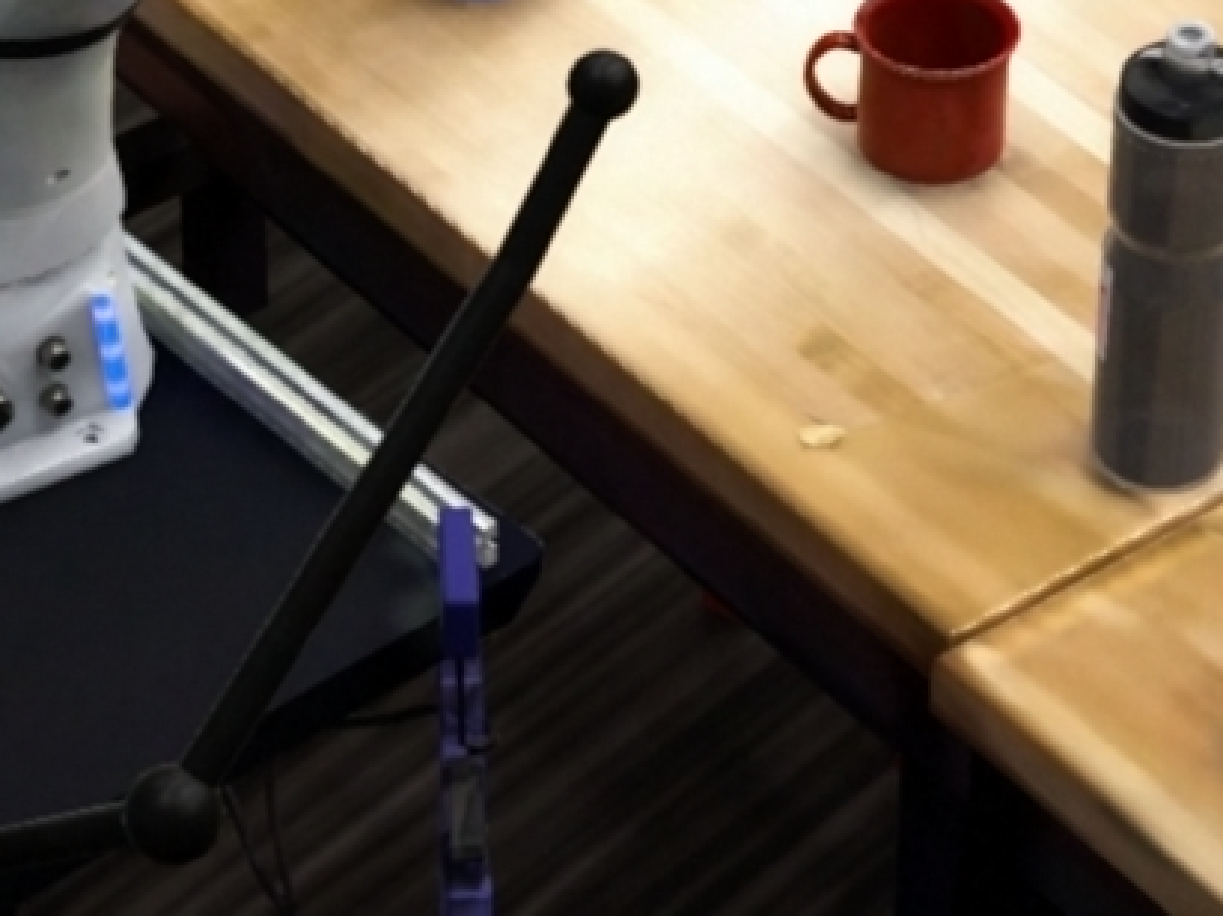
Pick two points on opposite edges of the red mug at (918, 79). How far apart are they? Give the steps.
True span ~ 11.1 cm
Edges: (803, 63), (1008, 92)
Apparent span = sqrt((1008 - 803)**2 + (92 - 63)**2) = 207 px
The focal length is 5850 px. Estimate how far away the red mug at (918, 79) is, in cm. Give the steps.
Depth = focal length * true span / apparent span = 5850 * 11.1 / 207 = 313.7 cm
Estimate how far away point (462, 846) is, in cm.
285.7
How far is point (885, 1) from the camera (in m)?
3.16
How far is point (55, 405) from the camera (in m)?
3.00
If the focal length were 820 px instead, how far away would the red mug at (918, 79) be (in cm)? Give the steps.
Depth = focal length * true span / apparent span = 820 * 11.1 / 207 = 44.0 cm
